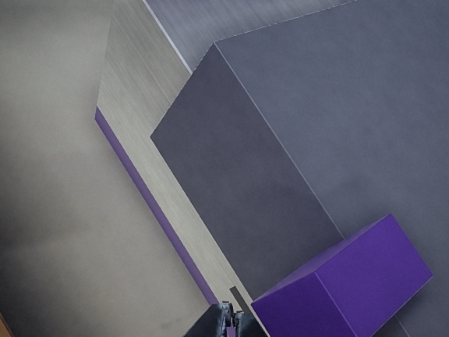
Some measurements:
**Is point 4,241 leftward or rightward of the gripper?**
left

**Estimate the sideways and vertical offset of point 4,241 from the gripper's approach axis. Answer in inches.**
2.9 left / 0.8 down

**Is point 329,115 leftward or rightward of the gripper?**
right

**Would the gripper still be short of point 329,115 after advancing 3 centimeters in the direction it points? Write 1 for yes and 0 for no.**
0

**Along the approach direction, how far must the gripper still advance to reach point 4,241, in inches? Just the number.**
2.0

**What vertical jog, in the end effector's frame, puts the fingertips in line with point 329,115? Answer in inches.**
1.5 up

